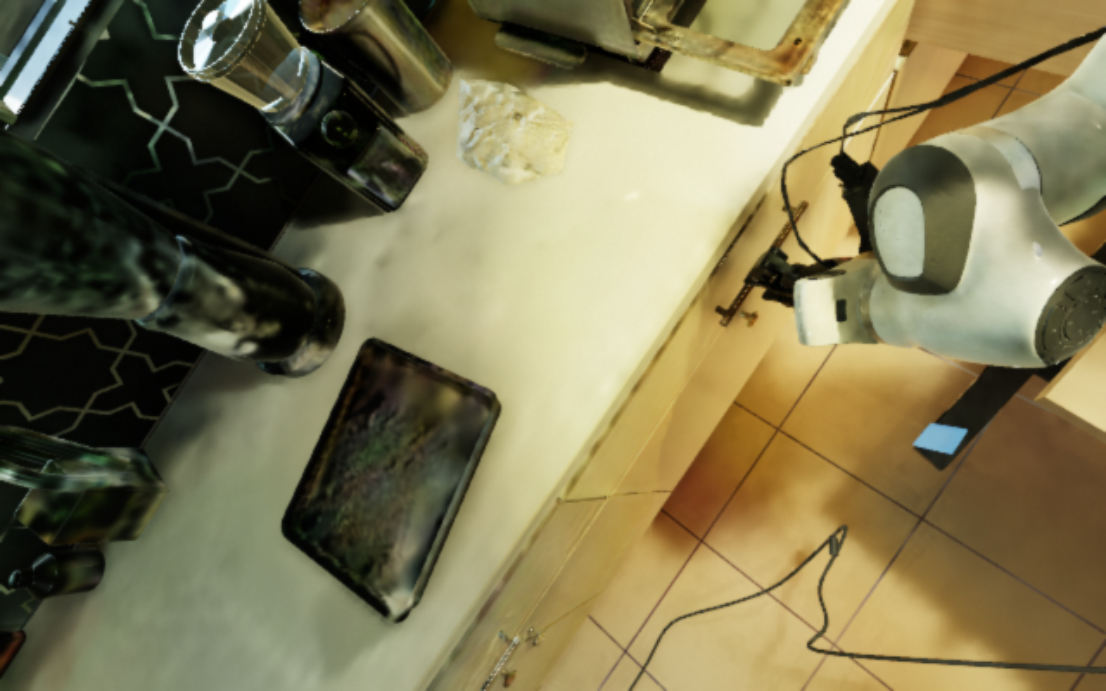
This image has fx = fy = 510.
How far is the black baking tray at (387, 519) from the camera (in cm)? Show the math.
Physical size ~ 28.7 cm
Edge pixels: (340, 582), (439, 366)
Apparent size = sqrt((439 - 340)**2 + (582 - 366)**2) = 238 px
Depth = focal length * physical size / apparent size = 510 * 28.7 / 238 = 61.5 cm
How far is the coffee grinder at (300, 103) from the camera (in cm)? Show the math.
Physical size ~ 11.0 cm
Edge pixels: (279, 134), (329, 63)
Apparent size = sqrt((329 - 279)**2 + (134 - 63)**2) = 87 px
Depth = focal length * physical size / apparent size = 510 * 11.0 / 87 = 64.5 cm
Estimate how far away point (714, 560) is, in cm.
133.4
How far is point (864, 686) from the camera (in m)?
1.16
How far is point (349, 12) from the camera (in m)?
0.73
